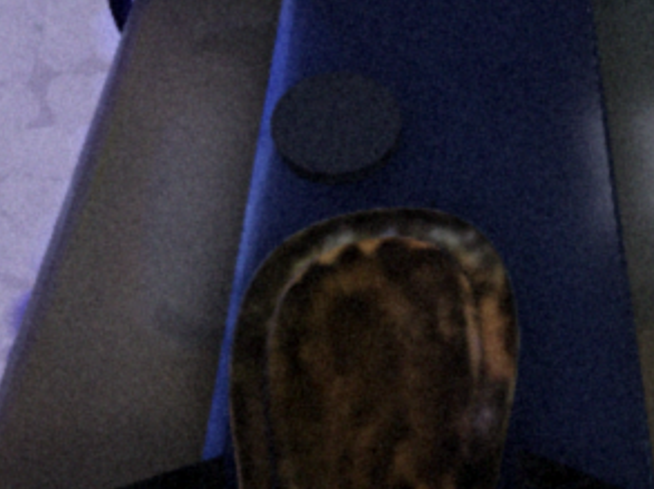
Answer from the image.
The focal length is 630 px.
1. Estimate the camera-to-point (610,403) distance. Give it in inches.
4.0
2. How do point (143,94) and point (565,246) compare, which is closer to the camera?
point (565,246)
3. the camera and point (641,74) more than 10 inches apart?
no
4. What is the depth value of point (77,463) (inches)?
4.7
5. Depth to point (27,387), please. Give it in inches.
5.1
